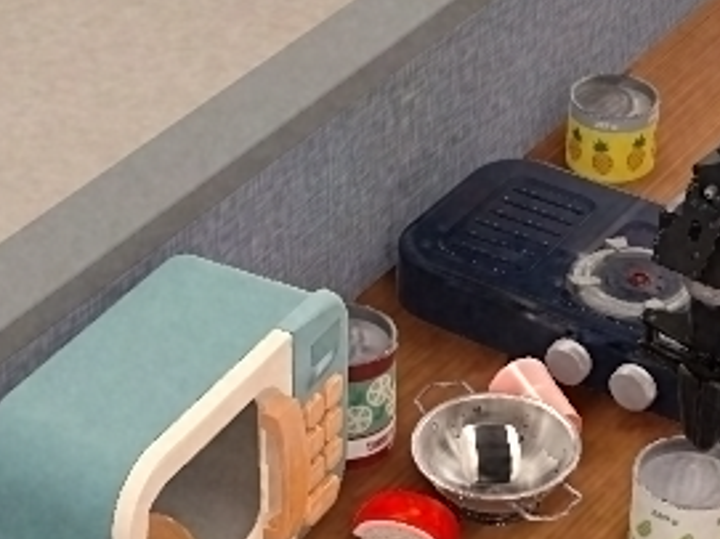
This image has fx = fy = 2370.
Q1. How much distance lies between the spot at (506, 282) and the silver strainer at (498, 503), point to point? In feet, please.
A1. 0.7 ft

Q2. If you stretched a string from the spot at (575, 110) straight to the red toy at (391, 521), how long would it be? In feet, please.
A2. 1.5 ft

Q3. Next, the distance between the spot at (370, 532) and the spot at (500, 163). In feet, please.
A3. 1.2 ft

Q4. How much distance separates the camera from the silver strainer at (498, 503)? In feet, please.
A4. 4.4 ft

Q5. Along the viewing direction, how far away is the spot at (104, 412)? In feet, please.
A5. 4.0 ft

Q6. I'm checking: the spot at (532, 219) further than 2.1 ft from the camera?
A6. yes

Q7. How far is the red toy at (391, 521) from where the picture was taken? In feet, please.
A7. 4.4 ft

